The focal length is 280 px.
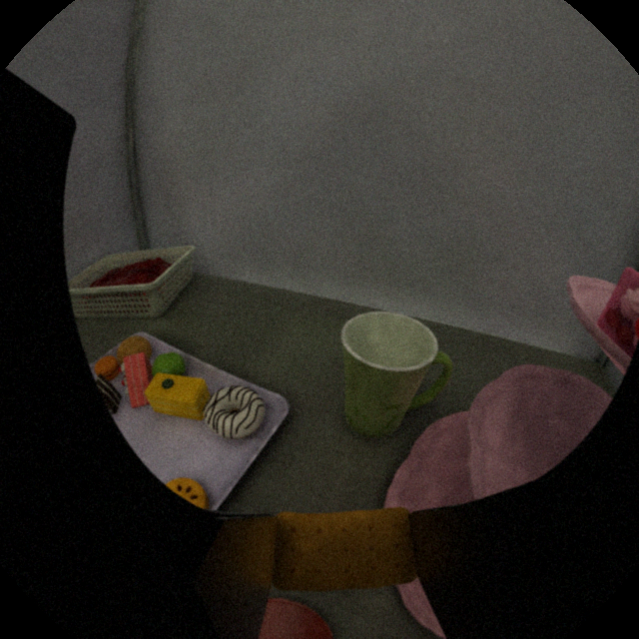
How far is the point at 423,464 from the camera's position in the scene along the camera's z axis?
0.225m

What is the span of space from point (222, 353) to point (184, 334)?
0.093 meters

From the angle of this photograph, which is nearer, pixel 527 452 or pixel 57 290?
pixel 57 290

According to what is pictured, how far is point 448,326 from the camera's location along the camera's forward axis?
45.5 centimetres

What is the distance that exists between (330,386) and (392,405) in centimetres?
11.6

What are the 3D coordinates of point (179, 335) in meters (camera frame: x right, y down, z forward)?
(-0.232, 0.027, 0.418)

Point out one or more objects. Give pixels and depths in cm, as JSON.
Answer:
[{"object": "green mug", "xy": [384, 356], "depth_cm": 29.0}, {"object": "white basket", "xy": [102, 291], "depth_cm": 41.2}, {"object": "rectangular biscuit", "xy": [348, 535], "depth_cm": 7.4}]

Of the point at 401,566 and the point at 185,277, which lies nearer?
the point at 401,566

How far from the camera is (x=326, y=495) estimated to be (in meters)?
0.216

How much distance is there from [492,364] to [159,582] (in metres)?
0.452

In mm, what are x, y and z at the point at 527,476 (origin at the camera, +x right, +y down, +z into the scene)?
(142, 107, 129)

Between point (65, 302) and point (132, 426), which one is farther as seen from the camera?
point (132, 426)

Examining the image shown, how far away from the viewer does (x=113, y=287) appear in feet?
1.351

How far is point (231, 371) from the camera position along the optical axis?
1.161 ft

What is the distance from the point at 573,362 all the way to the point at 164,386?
648mm

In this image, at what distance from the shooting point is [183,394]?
0.869 ft

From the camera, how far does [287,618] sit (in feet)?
0.380

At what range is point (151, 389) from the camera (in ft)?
0.872
